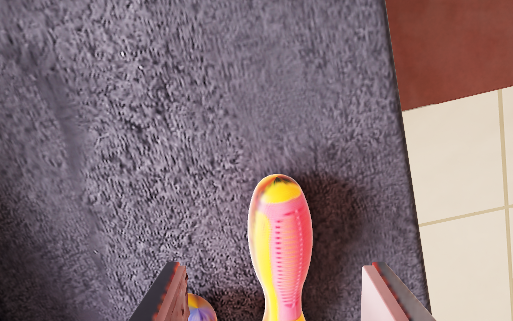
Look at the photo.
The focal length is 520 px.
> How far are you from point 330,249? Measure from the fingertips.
7.9 centimetres
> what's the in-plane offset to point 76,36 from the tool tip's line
left by 6.8 centimetres, up by 7.6 centimetres
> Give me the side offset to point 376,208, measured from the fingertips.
right by 4.3 centimetres
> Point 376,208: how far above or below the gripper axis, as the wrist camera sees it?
up by 1.0 centimetres
